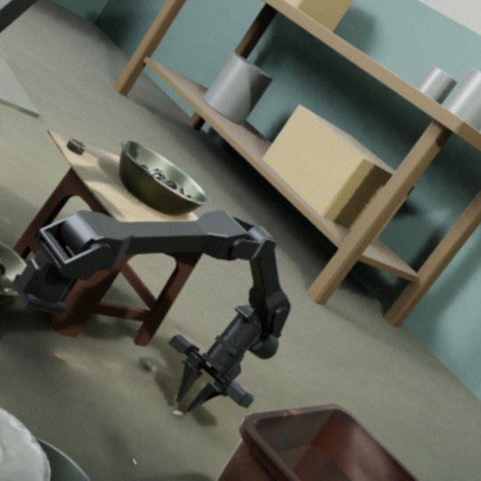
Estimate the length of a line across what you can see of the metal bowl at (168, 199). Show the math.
Real size: about 17.8 cm
Opposite edges: (120, 157), (197, 209)
Apparent size = sqrt((197 - 120)^2 + (209 - 157)^2) = 93 px
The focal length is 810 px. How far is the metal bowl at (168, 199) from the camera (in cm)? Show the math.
Distance from the camera = focal length * real size / apparent size = 810 * 17.8 / 93 = 155.0 cm
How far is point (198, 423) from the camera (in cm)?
154.3
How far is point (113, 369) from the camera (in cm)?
152.6
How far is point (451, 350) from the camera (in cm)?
304.9
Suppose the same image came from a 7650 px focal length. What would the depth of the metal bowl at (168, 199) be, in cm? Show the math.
Distance from the camera = focal length * real size / apparent size = 7650 * 17.8 / 93 = 1464.2 cm
